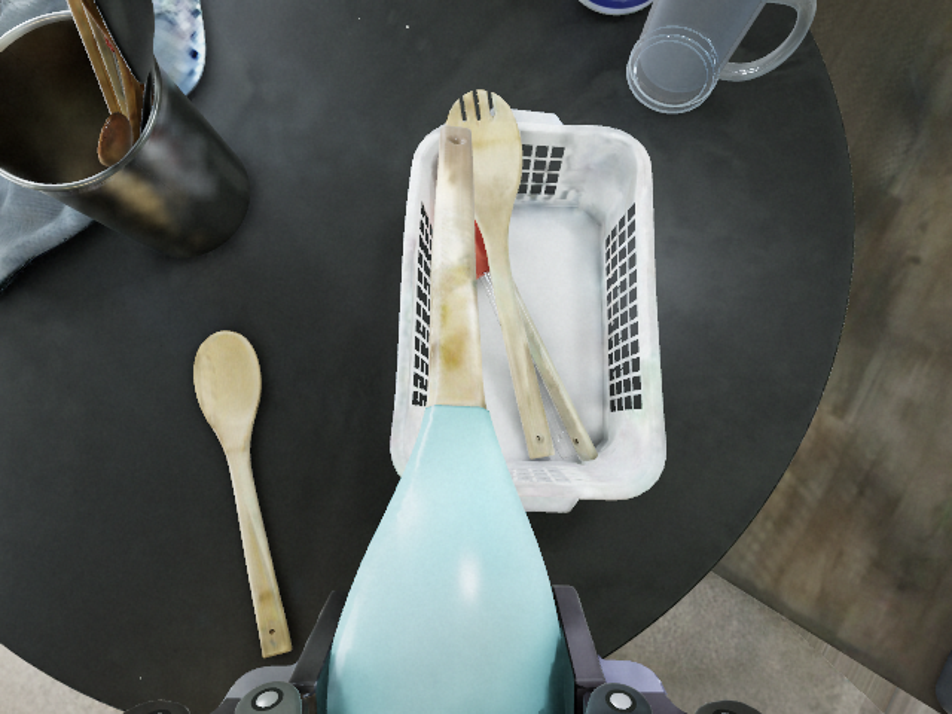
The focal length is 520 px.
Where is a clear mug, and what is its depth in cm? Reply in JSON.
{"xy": [661, 78], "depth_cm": 49.3}
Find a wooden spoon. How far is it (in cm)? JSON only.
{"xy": [234, 378], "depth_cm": 49.4}
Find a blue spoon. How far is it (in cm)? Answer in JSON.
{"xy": [491, 621], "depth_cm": 11.2}
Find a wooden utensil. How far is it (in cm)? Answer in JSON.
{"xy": [488, 139], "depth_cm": 41.0}
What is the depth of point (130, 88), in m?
0.377
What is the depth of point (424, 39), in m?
0.551
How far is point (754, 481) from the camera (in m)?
0.475
